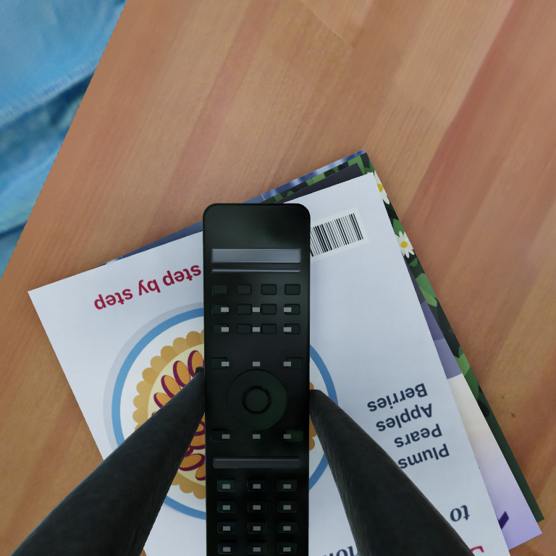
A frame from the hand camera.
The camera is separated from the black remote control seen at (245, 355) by 9.5 cm.
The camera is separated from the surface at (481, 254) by 16.1 cm.
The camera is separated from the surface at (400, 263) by 14.3 cm.
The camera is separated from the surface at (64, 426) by 16.0 cm.
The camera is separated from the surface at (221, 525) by 9.6 cm.
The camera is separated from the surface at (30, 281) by 15.6 cm.
